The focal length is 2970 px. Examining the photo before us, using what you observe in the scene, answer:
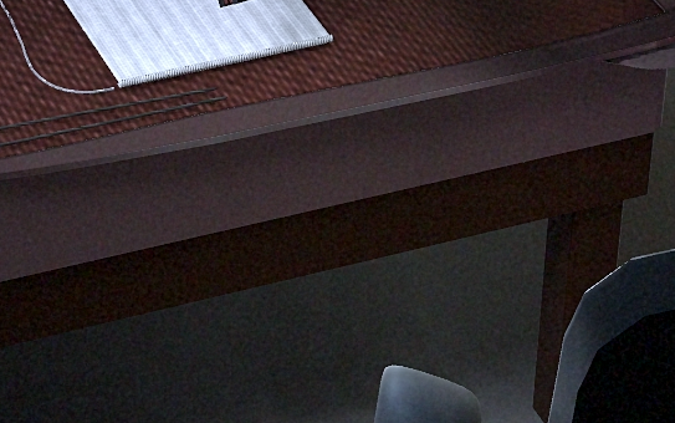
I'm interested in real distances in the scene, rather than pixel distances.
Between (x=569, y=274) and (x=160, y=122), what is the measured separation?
418 millimetres

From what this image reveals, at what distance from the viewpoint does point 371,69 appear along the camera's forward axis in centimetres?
215.1

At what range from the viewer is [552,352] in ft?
7.915

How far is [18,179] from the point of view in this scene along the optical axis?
80.96 inches

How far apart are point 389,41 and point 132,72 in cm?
19.4

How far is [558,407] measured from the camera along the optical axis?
1.074 metres

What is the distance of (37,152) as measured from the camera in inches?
80.89

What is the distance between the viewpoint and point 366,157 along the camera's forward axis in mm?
2171

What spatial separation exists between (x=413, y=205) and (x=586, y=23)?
188 mm

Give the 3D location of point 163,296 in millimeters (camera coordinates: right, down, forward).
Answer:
(-128, 62, 2179)

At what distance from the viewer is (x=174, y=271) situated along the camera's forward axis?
7.117 feet

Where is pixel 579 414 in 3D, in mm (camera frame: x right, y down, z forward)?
(87, 73, 1058)

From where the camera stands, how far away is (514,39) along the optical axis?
2.188 m

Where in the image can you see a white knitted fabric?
[149, 18]

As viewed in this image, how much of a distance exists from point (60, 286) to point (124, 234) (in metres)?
0.062
